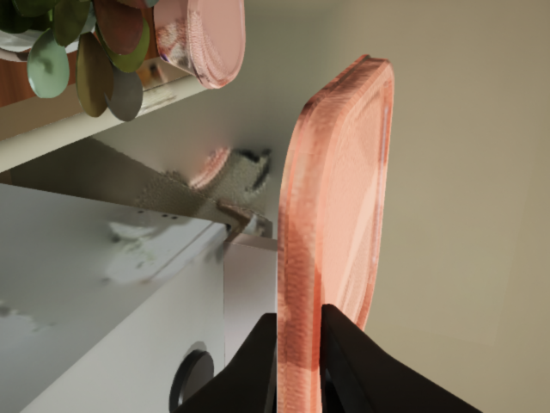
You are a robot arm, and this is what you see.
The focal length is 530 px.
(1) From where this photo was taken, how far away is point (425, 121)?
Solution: About 563 mm.
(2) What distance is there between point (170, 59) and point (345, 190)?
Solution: The distance is about 345 mm.
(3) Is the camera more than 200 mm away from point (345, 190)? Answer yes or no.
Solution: No
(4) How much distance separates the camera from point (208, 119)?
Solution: Its depth is about 652 mm.
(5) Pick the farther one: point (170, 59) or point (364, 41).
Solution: The farther one is point (364, 41).
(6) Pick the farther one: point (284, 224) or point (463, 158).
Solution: point (463, 158)
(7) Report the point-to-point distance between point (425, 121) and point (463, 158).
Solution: Just about 57 mm.
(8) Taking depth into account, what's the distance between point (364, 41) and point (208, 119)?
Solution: The distance is about 212 mm.
